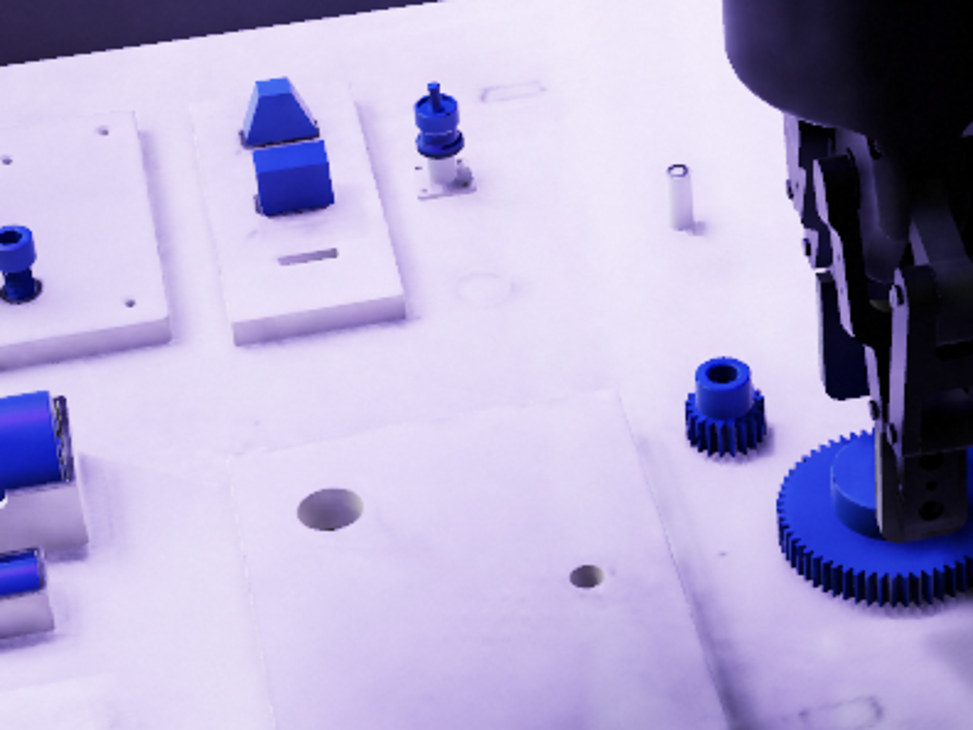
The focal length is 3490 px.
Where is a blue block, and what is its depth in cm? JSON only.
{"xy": [298, 178], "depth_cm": 101.2}
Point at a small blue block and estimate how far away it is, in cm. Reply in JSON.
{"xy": [283, 104], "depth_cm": 104.1}
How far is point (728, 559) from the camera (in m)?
0.909
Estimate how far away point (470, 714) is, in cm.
84.5
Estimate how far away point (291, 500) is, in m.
0.909
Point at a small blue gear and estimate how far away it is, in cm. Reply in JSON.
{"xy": [735, 416], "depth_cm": 93.8}
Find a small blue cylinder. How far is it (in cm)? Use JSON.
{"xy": [431, 124], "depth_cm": 102.6}
